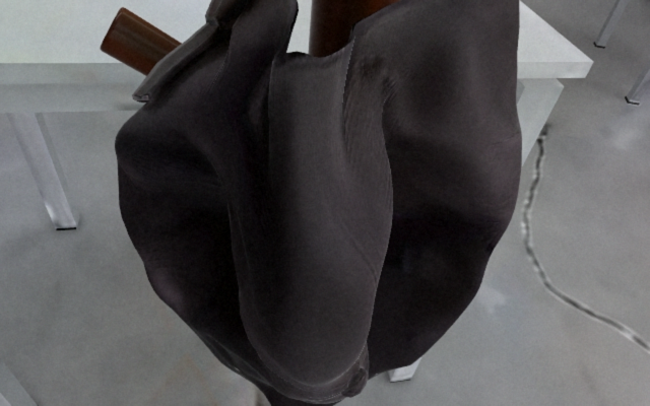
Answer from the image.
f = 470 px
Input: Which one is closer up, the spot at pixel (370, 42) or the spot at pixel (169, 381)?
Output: The spot at pixel (370, 42).
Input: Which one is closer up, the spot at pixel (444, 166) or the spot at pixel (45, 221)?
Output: The spot at pixel (444, 166).
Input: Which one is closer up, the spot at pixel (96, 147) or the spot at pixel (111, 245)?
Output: The spot at pixel (111, 245).
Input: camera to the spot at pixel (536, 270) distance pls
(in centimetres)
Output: 126 centimetres.
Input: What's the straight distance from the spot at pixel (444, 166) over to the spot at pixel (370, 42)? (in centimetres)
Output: 5 centimetres.
